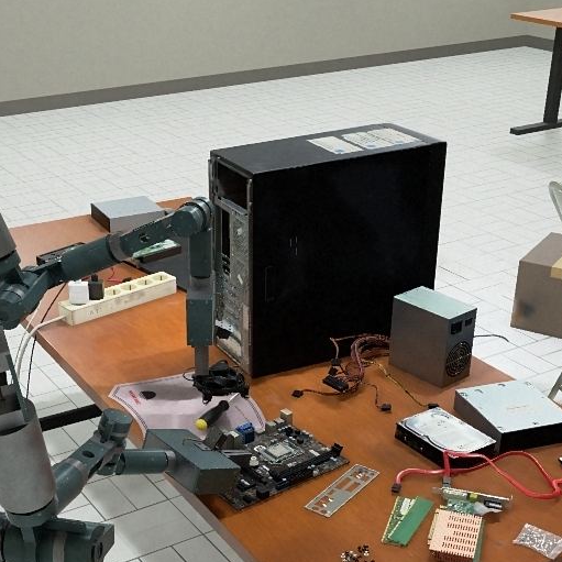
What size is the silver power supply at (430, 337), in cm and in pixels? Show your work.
Physical size ~ 18.0 cm
Edges: (425, 381), (437, 291)
Size in the image = sqrt((437 - 425)**2 + (381 - 291)**2) = 91 px
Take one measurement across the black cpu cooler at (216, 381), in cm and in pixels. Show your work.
Physical size ~ 9.9 cm
Edges: (192, 385), (245, 378)
Size in the image = sqrt((245 - 192)**2 + (385 - 378)**2) = 53 px
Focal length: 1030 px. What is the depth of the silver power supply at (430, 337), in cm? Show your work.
Distance from the camera = focal length * physical size / size in the image = 1030 * 18.0 / 91 = 203.7 cm
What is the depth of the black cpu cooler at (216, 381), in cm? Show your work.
Distance from the camera = focal length * physical size / size in the image = 1030 * 9.9 / 53 = 192.4 cm
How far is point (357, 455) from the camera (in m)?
1.782
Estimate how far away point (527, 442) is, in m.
1.789
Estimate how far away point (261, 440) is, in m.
1.820
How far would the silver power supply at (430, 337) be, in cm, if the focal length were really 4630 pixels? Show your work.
Distance from the camera = focal length * physical size / size in the image = 4630 * 18.0 / 91 = 915.8 cm
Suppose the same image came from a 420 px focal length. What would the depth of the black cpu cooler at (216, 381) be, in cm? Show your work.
Distance from the camera = focal length * physical size / size in the image = 420 * 9.9 / 53 = 78.5 cm
